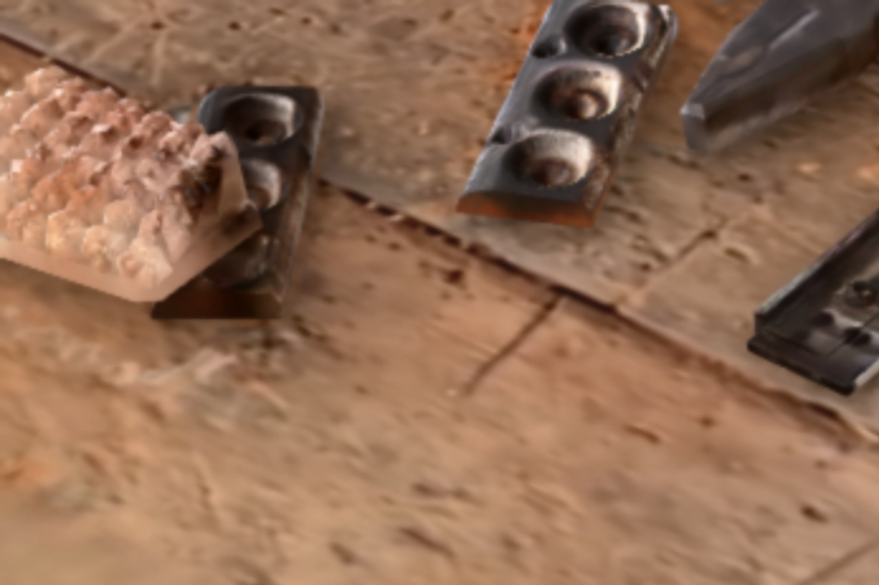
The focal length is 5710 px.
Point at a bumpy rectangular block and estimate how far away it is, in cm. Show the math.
Pixel: (64, 140)
Edge pixels: (90, 286), (149, 109)
Apparent span = √((149 - 90)² + (286 - 109)²) = 187 px
True span ≈ 4.7 cm
Depth = focal length × true span / apparent span = 5710 × 4.7 / 187 = 143.5 cm
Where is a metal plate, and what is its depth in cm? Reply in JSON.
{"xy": [606, 46], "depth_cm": 146.1}
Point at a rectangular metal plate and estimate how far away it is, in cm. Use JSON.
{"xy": [824, 338], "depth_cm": 136.5}
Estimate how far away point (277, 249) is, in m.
1.391
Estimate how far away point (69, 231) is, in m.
1.369
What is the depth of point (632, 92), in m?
1.435
